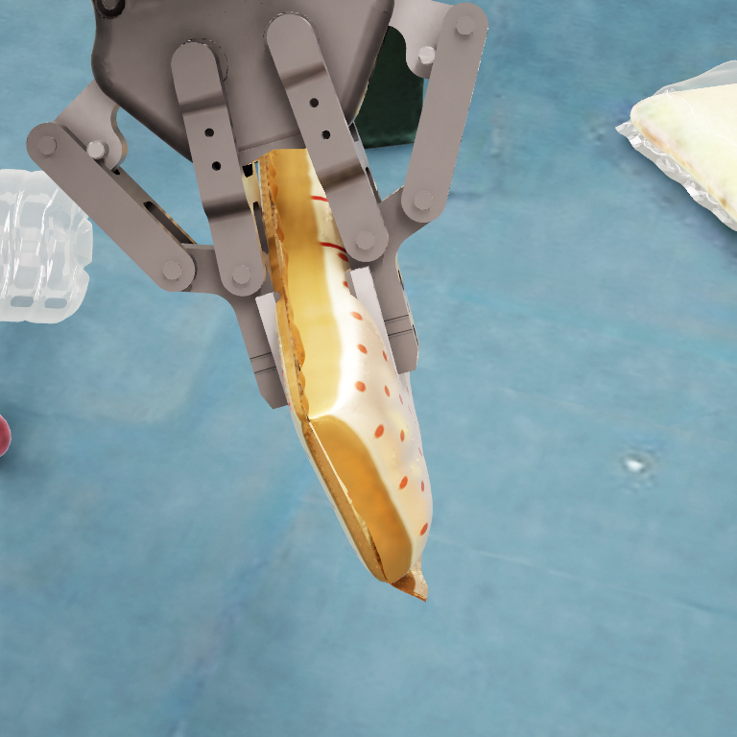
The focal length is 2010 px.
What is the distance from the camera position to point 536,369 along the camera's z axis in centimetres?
84.3

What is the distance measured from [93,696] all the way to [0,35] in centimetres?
42.7

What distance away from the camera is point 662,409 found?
82.5cm

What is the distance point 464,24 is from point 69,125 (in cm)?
11.1

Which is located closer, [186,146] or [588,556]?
[186,146]

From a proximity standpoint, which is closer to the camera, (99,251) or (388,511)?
(388,511)

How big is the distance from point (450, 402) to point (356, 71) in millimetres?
310

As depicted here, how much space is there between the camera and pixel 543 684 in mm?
726

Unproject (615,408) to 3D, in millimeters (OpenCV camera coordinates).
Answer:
(102, 16, 826)

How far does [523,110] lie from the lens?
973mm

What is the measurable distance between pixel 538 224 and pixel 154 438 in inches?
8.31

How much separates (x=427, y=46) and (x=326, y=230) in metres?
0.062

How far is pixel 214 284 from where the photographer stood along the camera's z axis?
550 mm

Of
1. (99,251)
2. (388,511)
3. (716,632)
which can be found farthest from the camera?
(99,251)

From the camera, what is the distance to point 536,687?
2.378 ft

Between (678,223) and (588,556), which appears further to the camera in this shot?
(678,223)

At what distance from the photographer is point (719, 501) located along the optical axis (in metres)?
0.788

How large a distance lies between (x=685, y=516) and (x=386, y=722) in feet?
0.497

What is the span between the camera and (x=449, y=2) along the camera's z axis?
1.041m

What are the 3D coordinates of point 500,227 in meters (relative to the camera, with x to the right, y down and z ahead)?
(0.060, -0.064, 0.910)

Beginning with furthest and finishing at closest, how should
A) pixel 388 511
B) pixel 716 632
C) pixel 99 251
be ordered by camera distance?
pixel 99 251, pixel 716 632, pixel 388 511

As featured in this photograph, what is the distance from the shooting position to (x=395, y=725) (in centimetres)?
71.4

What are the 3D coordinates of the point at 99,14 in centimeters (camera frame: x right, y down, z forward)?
(-7.2, -9.5, 54.0)
